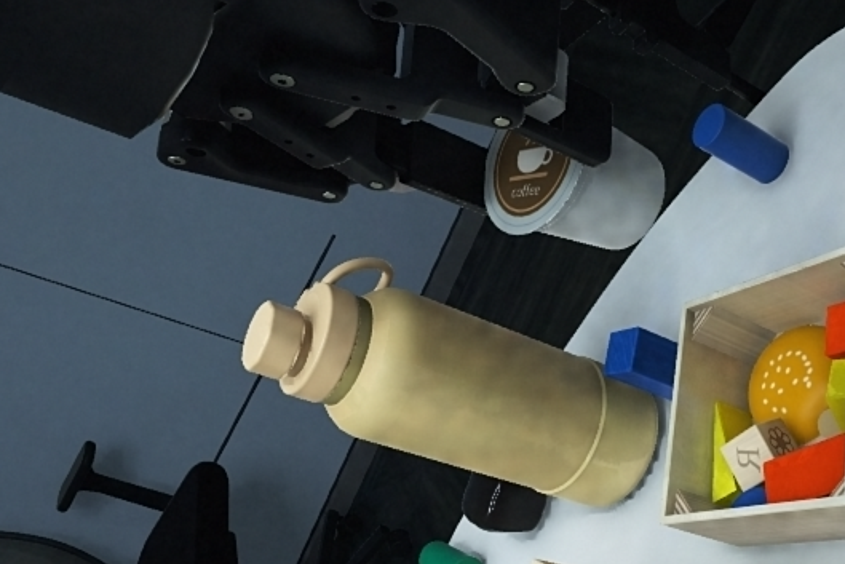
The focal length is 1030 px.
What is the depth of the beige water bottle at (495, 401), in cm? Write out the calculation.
Physical size ≈ 9.0 cm
Endpoints: (471, 471), (519, 334)
Apparent size = √((519 − 471)² + (471 − 334)²) = 145 px
Depth = focal length × physical size ÷ apparent size = 1030 × 9.0 ÷ 145 = 63.9 cm
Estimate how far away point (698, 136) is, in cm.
64.0
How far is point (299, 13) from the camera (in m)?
0.242
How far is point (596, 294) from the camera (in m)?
2.193
